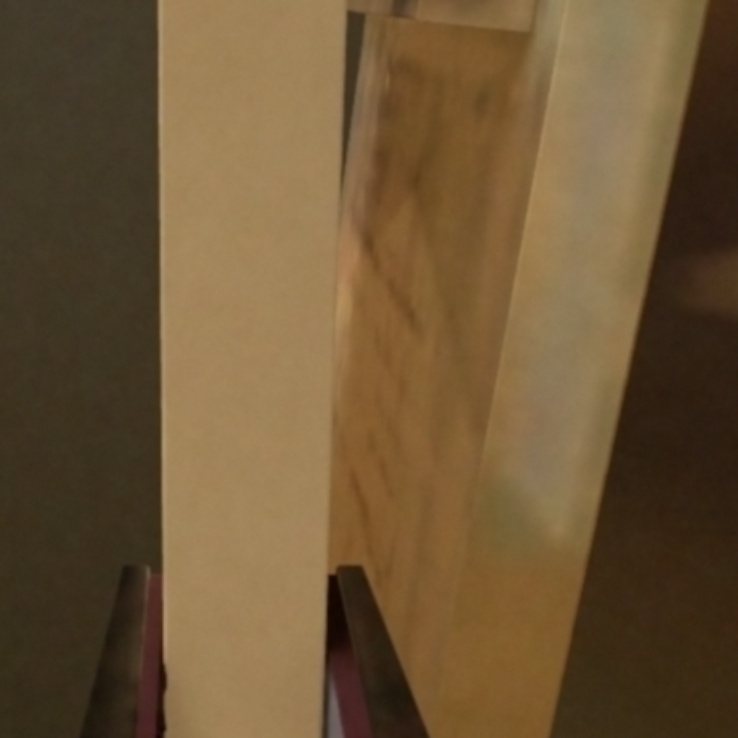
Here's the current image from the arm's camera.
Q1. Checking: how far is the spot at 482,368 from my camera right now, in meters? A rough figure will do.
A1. Roughly 0.23 meters

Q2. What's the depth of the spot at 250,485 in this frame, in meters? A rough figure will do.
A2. Roughly 0.15 meters

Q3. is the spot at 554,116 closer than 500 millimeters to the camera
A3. Yes

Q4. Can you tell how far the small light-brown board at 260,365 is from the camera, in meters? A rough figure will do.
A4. Roughly 0.15 meters

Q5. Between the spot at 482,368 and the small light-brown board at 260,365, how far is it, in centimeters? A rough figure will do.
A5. Roughly 9 centimeters

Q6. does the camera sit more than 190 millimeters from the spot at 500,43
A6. Yes

